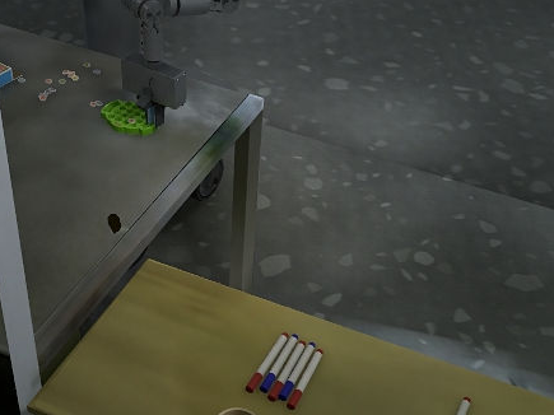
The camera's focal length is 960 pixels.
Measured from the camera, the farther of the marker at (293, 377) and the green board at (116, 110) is the green board.
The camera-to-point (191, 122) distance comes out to 2.3 meters.
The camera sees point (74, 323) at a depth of 1.8 meters.
